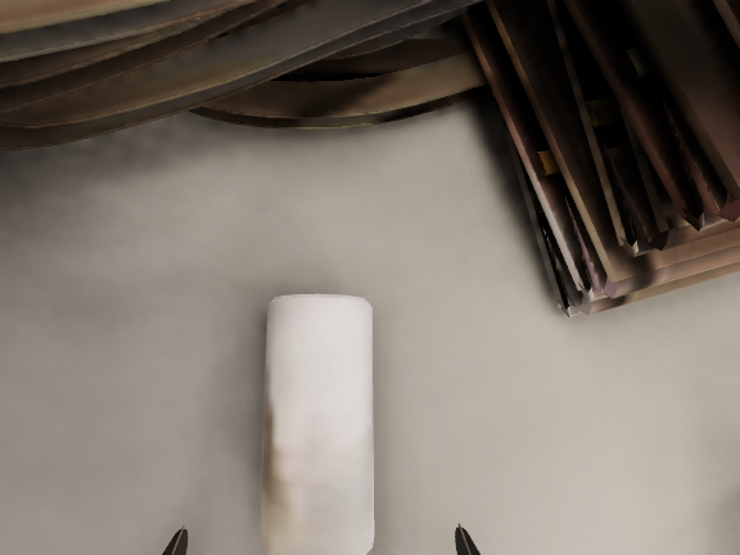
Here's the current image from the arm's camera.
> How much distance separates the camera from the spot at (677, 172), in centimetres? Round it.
From the lens, the spot at (677, 172) is about 12cm away.
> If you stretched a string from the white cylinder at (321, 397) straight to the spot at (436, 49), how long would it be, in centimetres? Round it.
The white cylinder at (321, 397) and the spot at (436, 49) are 14cm apart.
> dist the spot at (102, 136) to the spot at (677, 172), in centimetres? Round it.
The actual distance between the spot at (102, 136) and the spot at (677, 172) is close to 20cm.
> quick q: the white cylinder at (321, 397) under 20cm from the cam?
yes
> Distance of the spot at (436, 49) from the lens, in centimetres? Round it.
The camera is separated from the spot at (436, 49) by 16cm.
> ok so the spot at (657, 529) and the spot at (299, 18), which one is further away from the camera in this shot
Of the two, the spot at (657, 529) and the spot at (299, 18), the farther is the spot at (657, 529).
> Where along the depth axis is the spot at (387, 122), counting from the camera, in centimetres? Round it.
The range from the camera to the spot at (387, 122) is 17cm.
